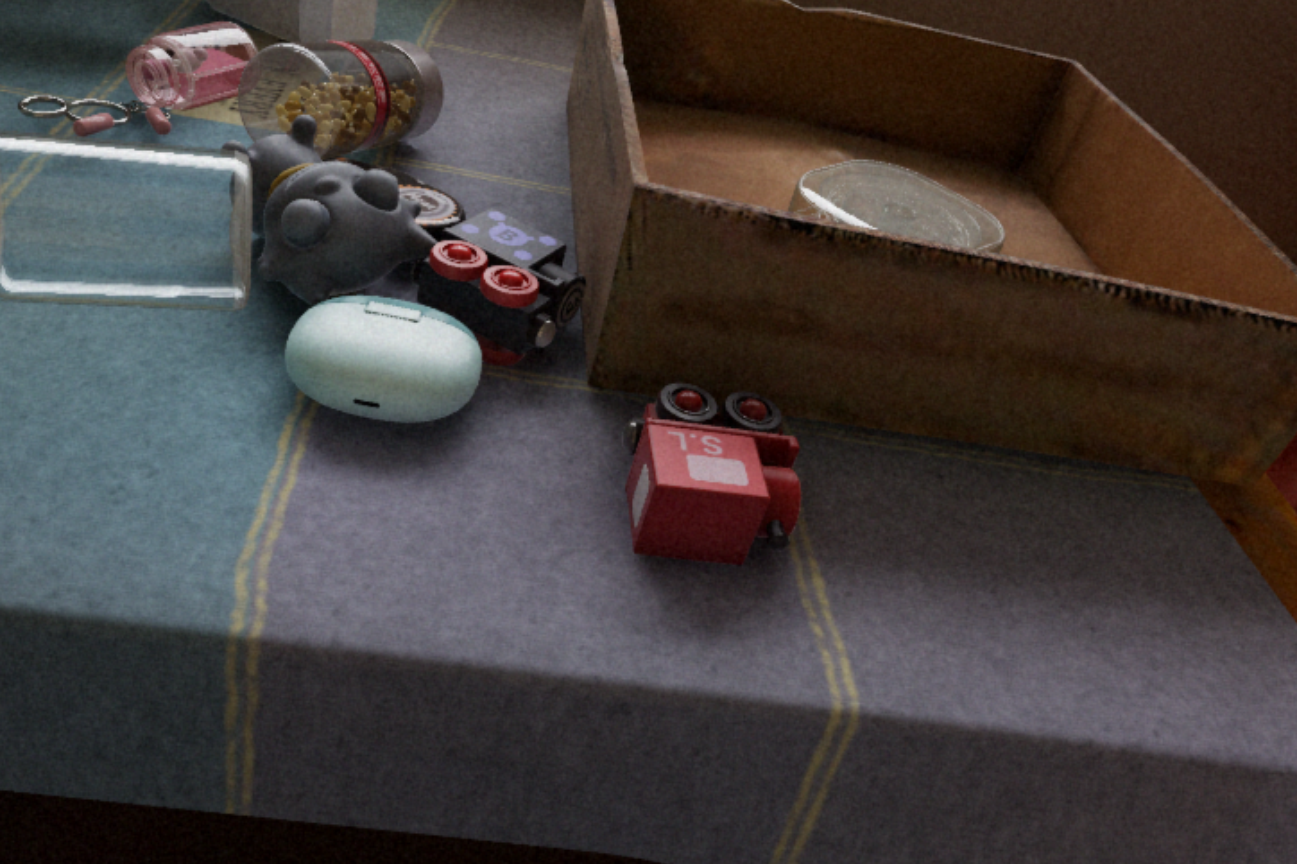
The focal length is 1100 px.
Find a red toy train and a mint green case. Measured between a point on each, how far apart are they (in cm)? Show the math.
Red toy train: at (672, 493), depth ≈ 29.4 cm
Mint green case: at (328, 352), depth ≈ 32.1 cm
Gap in the image plane ≈ 10.6 cm
Depth gap = 32.1 - 29.4 = 2.7 cm
Distance = sqrt(gap in the image plane^2 + depth gap^2) = sqrt(10.6^2 + 2.7^2) = 10.9 cm
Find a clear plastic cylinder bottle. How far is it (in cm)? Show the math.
Location: (146, 201)
Edge pixels: (105, 306), (113, 140)
Span in the image = sqrt((113 - 105)^2 + (306 - 140)^2) = 166 px
Real span ≈ 5.0 cm
Distance = focal length * real span / span in the image = 1100 * 5.0 / 166 = 33.1 cm
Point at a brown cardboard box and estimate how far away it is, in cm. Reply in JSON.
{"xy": [1091, 287], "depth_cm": 34.2}
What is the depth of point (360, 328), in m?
0.33
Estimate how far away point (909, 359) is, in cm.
35.9
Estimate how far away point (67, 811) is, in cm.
80.1
